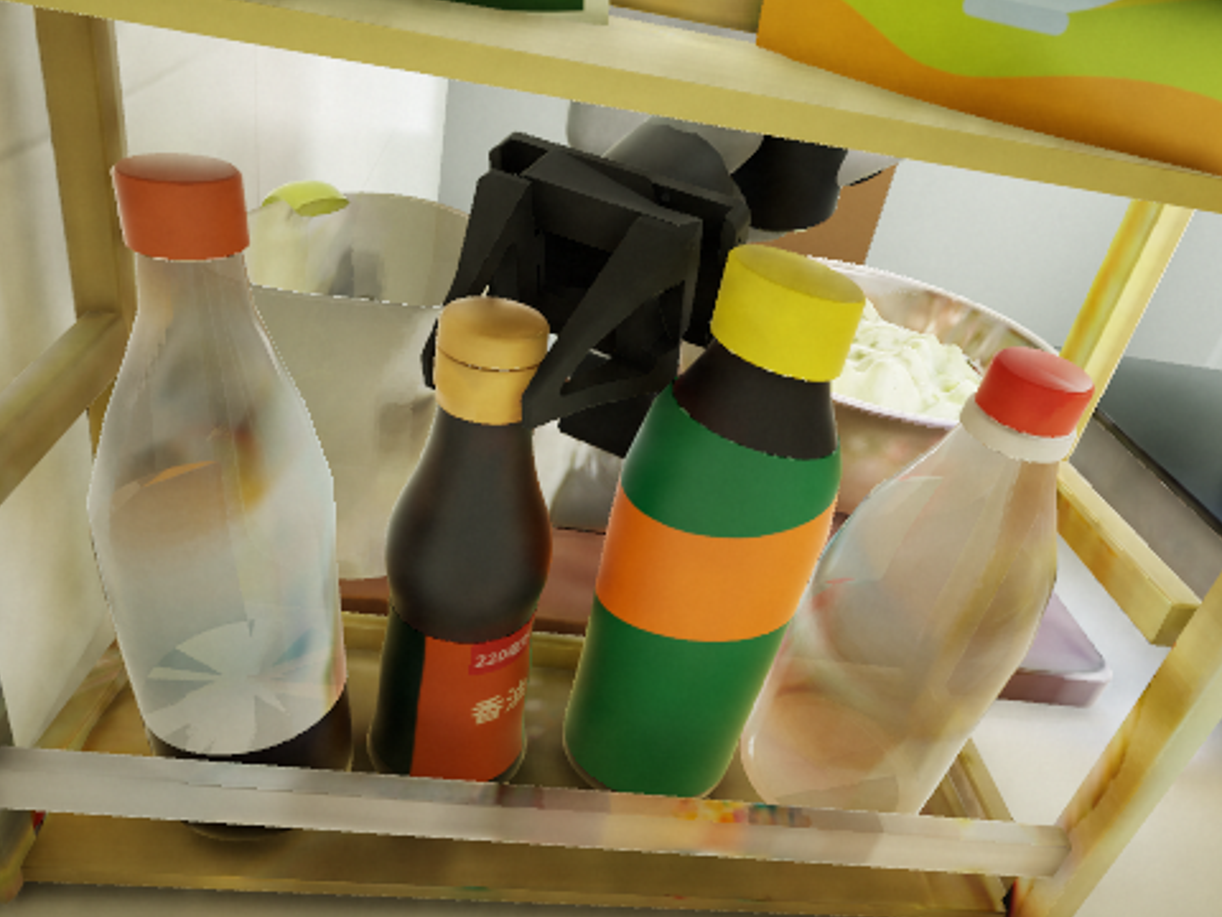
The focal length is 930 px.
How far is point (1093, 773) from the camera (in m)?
0.34
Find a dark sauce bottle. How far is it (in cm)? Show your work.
Position in the image: (487, 536)
Edges: (387, 531), (552, 546)
Size in the image = sqrt((552 - 387)**2 + (546 - 531)**2) = 166 px
Real size ~ 5.8 cm
Distance from the camera = focal length * real size / size in the image = 930 * 5.8 / 166 = 32.5 cm
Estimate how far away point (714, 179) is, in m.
0.36
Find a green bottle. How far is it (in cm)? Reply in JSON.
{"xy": [729, 439], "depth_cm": 29.8}
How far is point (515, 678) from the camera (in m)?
0.36
